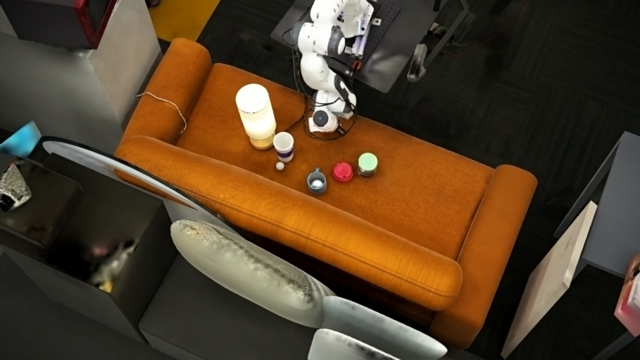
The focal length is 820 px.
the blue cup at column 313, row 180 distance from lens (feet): 12.2
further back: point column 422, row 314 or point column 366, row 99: point column 366, row 99
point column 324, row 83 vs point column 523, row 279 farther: point column 523, row 279
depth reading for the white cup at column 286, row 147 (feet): 12.4
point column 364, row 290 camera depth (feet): 12.2
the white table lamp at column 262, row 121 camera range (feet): 11.6
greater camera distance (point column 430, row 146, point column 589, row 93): point column 589, row 93
